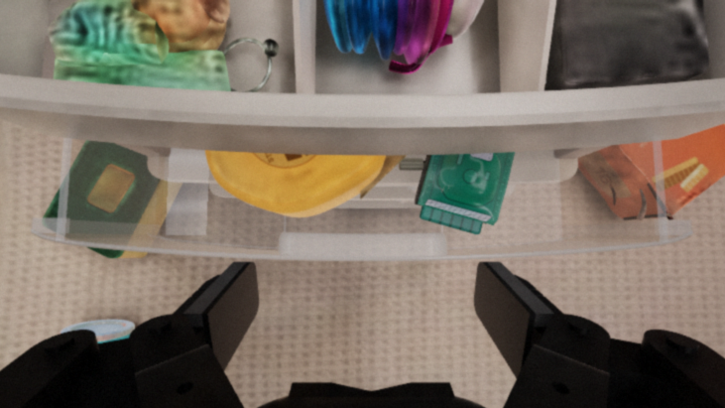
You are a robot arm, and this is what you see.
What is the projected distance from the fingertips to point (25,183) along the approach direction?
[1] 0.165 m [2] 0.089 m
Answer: [1] 0.165 m
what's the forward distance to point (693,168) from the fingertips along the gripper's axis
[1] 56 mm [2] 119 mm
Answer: [2] 119 mm
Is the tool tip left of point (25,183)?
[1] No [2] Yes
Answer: [1] No
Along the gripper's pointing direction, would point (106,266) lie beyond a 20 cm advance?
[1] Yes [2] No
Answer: [2] No
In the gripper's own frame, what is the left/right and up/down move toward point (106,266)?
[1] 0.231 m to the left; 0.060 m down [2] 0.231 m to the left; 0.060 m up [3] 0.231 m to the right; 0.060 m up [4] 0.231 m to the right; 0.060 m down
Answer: [1] 0.231 m to the left; 0.060 m down
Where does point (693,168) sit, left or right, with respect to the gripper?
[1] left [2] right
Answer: [2] right
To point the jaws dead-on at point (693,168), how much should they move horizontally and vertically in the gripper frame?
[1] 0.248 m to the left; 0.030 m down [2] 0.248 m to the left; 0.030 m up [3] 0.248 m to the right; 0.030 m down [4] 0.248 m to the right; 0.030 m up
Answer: [4] 0.248 m to the right; 0.030 m up
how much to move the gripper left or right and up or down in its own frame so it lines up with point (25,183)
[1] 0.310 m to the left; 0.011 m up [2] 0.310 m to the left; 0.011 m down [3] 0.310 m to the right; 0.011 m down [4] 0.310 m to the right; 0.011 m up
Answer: [1] 0.310 m to the left; 0.011 m up
